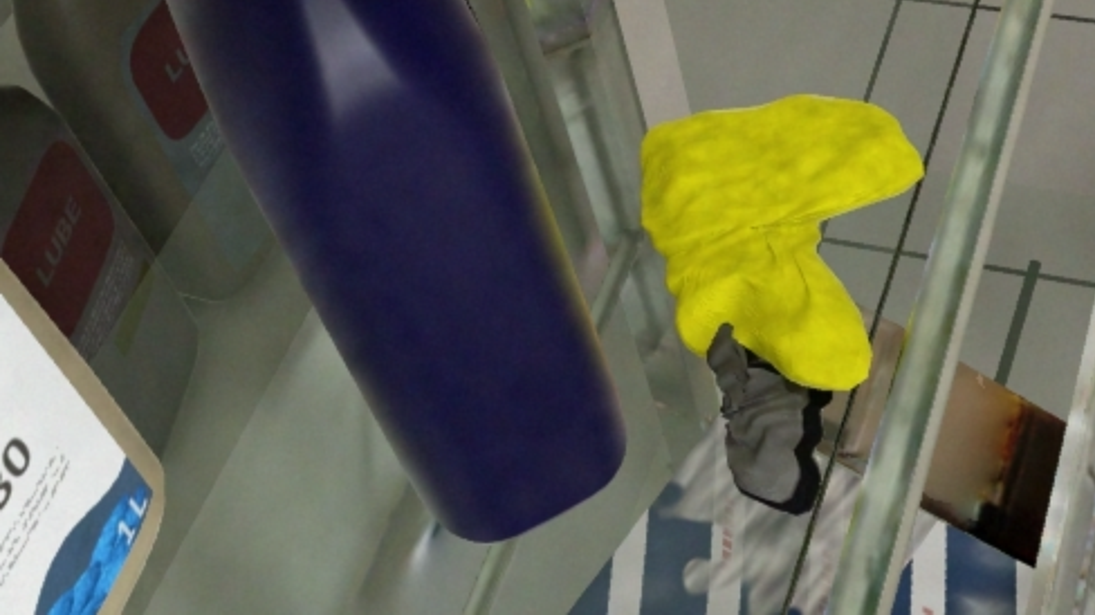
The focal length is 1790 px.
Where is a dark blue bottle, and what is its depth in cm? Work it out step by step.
Pixel: (384, 256)
Edge pixels: (285, 253), (529, 149)
Size in the image = √((529 - 285)² + (253 - 149)²) = 265 px
True size ≈ 5.6 cm
Depth = focal length · true size / size in the image = 1790 · 5.6 / 265 = 37.8 cm
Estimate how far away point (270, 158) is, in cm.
35.7
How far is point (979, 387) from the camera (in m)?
0.872
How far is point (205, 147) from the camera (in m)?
0.862
